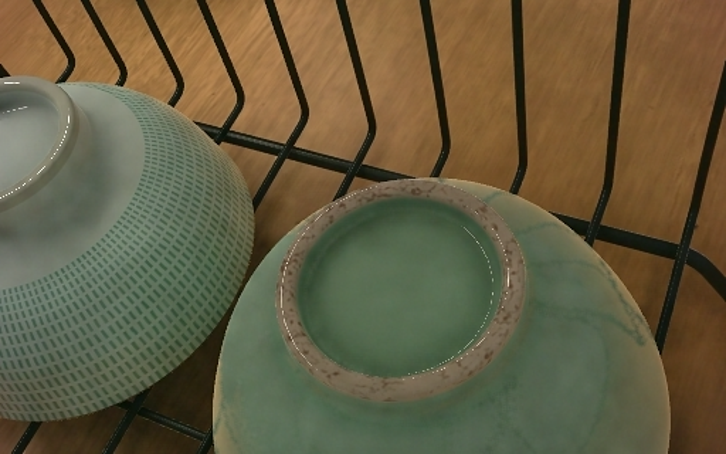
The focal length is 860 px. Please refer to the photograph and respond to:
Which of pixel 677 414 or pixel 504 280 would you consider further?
pixel 677 414

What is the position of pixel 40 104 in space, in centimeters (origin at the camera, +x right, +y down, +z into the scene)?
(-9.1, -3.5, 24.2)

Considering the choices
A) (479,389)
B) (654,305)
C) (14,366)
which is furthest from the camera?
(654,305)

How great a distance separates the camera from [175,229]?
23.7 centimetres

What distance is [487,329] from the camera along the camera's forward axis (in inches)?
6.59

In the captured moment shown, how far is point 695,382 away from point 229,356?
0.446 feet

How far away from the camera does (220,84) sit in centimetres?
35.2

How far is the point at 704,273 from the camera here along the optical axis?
0.243 m

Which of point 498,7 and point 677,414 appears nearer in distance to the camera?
point 677,414

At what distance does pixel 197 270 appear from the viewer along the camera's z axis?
9.51 inches

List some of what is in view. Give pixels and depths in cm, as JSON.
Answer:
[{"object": "black wire dish rack", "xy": [662, 247], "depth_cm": 24.4}]

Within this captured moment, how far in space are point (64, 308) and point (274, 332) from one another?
69 millimetres

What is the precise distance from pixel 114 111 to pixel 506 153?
0.136m

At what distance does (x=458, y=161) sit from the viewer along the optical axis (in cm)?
30.7

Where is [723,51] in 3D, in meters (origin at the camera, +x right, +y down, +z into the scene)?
(0.132, -0.064, 0.313)

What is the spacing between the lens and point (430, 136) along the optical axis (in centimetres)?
31.6

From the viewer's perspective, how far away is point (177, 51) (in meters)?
0.368

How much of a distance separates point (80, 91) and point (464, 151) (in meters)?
0.133
